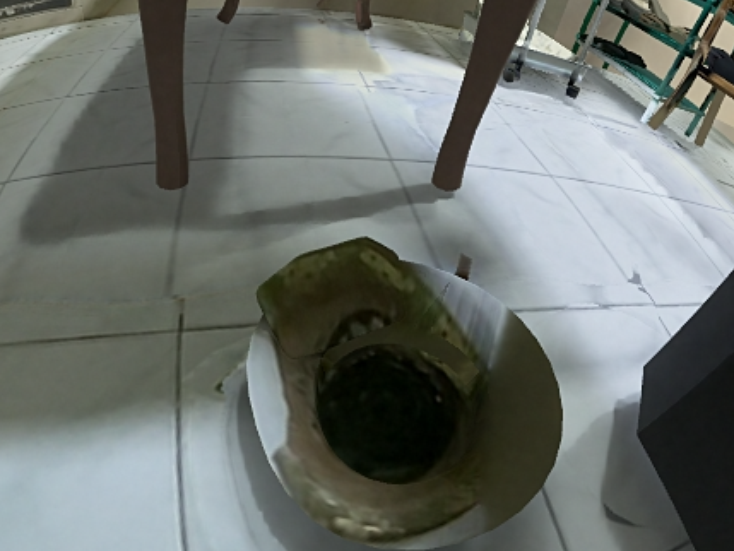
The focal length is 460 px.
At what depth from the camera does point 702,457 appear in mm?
264

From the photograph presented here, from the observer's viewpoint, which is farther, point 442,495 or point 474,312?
point 474,312

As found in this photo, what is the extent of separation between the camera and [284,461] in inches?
10.65

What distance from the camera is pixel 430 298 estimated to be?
0.406 metres

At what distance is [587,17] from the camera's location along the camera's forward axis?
1.413 m

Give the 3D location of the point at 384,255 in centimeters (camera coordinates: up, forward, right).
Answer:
(1.8, 40.8, 1.5)

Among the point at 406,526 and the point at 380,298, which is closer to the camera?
the point at 406,526

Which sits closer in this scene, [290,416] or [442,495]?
[442,495]

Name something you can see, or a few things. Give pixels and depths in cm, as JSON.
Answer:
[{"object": "broken pot", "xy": [442, 421], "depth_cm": 35.9}, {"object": "brown shoe rack", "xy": [726, 2], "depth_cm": 82.5}]

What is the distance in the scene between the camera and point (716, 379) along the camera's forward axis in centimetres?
25.8

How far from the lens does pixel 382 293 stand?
15.56 inches

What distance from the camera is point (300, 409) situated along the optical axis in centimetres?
31.9

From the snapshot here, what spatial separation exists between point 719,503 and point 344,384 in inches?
12.78

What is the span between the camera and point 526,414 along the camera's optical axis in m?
0.334

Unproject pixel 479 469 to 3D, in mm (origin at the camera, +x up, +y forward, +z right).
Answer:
(-140, 304, 82)

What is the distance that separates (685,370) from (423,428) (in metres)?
0.226

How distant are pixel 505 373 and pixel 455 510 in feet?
0.446

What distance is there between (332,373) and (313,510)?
0.142 m
